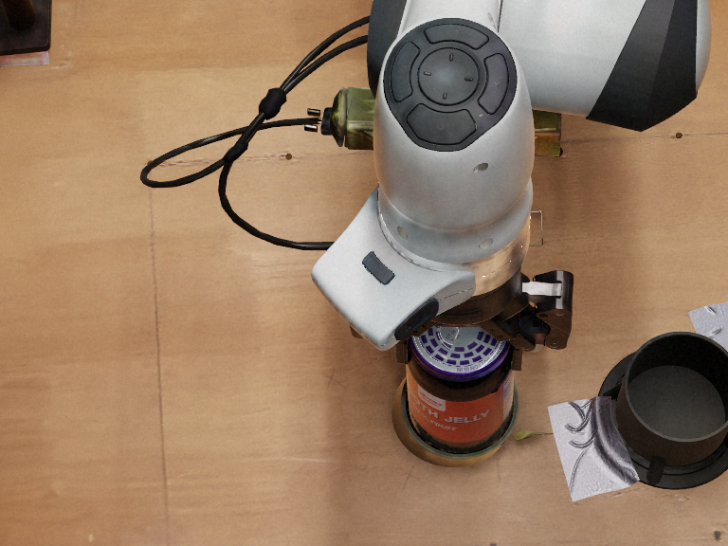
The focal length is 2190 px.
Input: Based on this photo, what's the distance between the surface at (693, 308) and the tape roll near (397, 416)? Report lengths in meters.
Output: About 0.23 m
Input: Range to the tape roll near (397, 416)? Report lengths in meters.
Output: About 1.52 m
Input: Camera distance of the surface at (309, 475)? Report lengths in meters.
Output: About 1.52 m
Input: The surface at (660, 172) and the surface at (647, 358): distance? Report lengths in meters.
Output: About 0.16 m
